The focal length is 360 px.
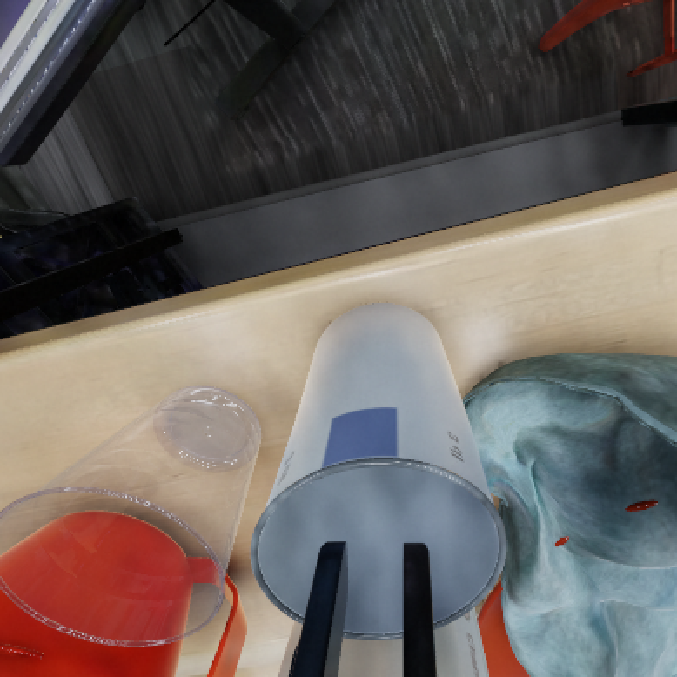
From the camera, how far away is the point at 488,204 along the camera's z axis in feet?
3.232

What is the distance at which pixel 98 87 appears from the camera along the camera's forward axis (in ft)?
3.495

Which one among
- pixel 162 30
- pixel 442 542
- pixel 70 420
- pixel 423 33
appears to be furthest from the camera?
pixel 162 30

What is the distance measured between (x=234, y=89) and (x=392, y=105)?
43.2cm

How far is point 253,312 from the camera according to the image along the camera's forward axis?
0.633ft

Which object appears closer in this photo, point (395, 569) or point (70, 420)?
point (395, 569)

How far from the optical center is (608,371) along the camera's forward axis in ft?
0.425

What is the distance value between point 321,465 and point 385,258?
4.02 inches

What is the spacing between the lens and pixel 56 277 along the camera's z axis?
867 mm

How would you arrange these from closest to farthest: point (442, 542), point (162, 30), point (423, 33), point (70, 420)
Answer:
point (442, 542)
point (70, 420)
point (423, 33)
point (162, 30)

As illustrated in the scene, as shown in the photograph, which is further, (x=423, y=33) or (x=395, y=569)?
(x=423, y=33)

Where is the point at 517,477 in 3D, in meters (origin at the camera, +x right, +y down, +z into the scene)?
(0.108, 0.076, 0.211)

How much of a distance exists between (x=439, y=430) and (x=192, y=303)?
154mm

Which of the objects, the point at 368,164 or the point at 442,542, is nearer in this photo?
the point at 442,542

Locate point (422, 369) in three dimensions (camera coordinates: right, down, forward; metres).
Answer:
(0.033, 0.008, 0.128)

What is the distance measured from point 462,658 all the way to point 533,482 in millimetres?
86

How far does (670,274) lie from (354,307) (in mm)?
155

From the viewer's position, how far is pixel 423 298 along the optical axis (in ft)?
0.562

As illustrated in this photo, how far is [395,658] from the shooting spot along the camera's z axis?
0.523 feet

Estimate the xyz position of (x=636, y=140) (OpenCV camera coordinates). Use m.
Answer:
(0.881, -0.581, 0.790)

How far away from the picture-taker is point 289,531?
5.67 inches

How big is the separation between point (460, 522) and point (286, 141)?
113.1cm

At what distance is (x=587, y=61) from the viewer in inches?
28.38
